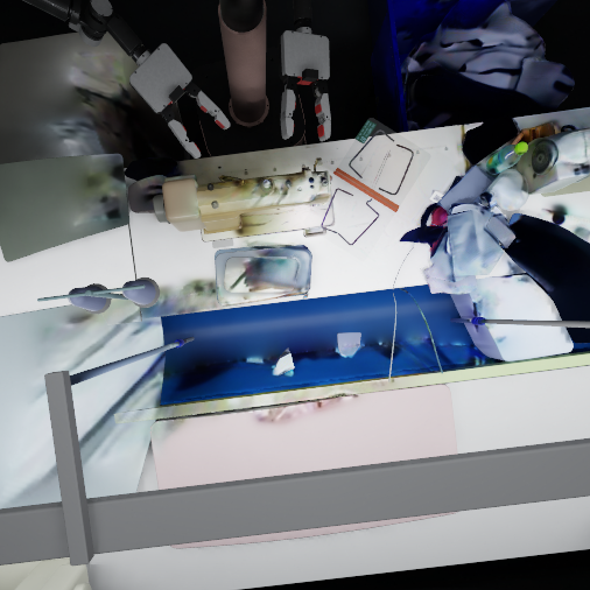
For this image, determine the depth of the flat grey panel at pixel [50, 194]. Answer in metres. Digits only.
Answer: 1.31
I'd like to know which is nearer the camera: the clear sewing template at pixel [374, 204] or pixel [168, 22].
Answer: clear sewing template at pixel [374, 204]
Guess how far pixel [510, 388] is from the lens. Answer in metres. Digits only.
Answer: 1.47
